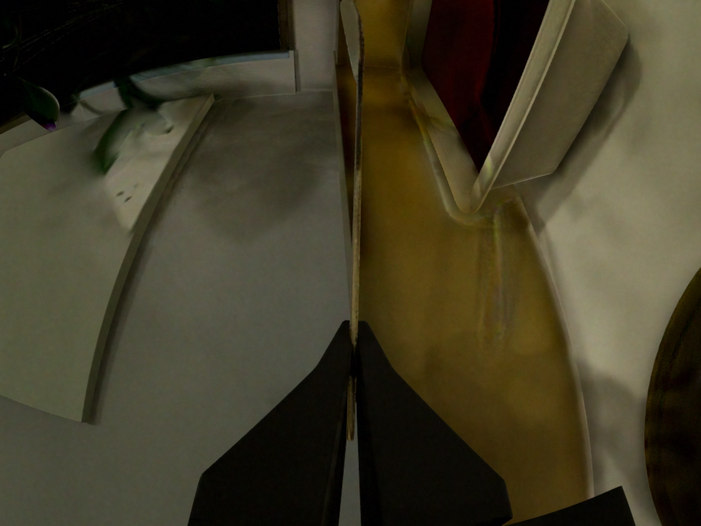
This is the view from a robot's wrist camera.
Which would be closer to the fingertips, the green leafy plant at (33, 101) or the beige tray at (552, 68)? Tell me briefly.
The beige tray is the closer one.
